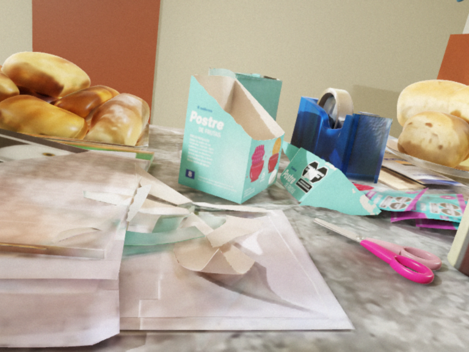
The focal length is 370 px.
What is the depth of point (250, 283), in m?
0.25
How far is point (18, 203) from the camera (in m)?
0.26
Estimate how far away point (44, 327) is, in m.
0.18
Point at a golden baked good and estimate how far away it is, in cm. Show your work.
Pixel: (54, 81)
Opposite edges: (40, 92), (52, 55)
Size in pixels = sqrt((52 - 40)^2 + (92 - 55)^2) = 39 px
Actual size: about 5.5 cm
Distance from the camera = focal length * actual size / size in pixels = 370 * 5.5 / 39 = 52.2 cm
